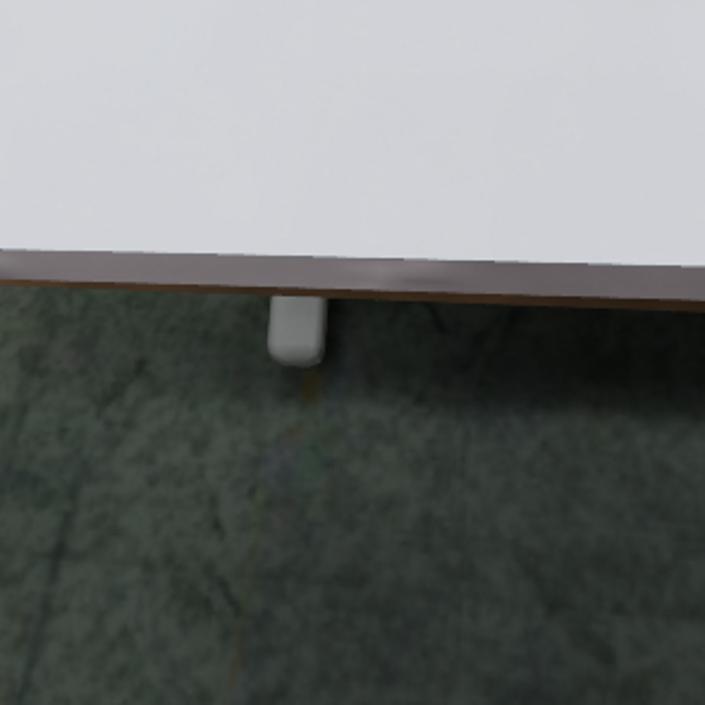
nearer to lens (the spot at (99,357) / the spot at (77,268)): the spot at (77,268)
farther from viewpoint the spot at (414,44) vs the spot at (622,598): the spot at (622,598)
the spot at (426,146) camera depth: 22.7 centimeters
lens-to-spot at (486,60) distance: 23.4 centimeters
distance from the spot at (622,598) to the spot at (469,687): 16.8 centimeters
dist the spot at (486,60) to the spot at (414,44): 2.1 centimeters
